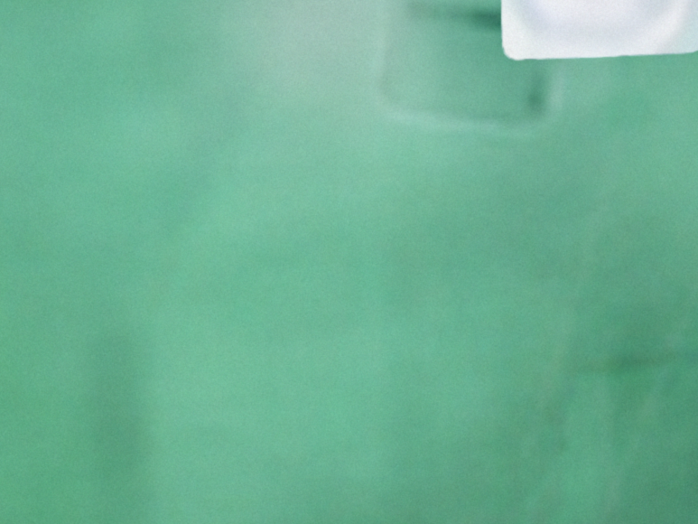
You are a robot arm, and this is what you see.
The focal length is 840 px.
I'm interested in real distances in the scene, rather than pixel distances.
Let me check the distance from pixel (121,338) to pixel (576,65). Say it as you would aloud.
Four inches.
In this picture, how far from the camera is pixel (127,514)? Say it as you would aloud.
Seven inches.
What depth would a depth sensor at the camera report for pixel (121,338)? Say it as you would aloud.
Six inches.
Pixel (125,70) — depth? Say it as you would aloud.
Six inches.
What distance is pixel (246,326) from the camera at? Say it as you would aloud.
Six inches.
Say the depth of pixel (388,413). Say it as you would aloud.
Six inches.
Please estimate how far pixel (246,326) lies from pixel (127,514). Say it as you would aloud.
Two inches.
